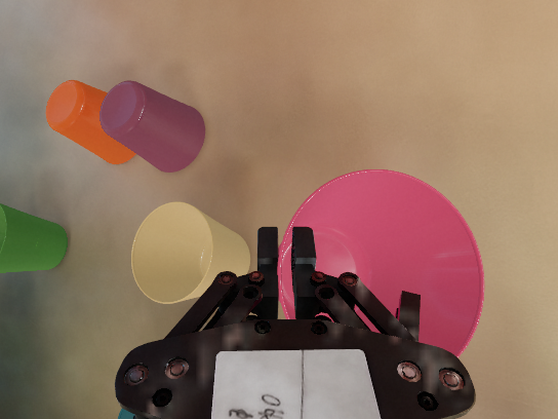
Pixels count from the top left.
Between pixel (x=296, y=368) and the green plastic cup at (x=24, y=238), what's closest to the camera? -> pixel (x=296, y=368)
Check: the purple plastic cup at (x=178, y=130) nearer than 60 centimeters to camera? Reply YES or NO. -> YES.
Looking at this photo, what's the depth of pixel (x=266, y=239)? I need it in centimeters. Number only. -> 15.3
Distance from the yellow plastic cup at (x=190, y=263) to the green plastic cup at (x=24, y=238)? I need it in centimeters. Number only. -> 19.2
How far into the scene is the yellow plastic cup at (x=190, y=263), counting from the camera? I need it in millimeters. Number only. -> 384
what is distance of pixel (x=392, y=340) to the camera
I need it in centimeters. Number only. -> 11.4
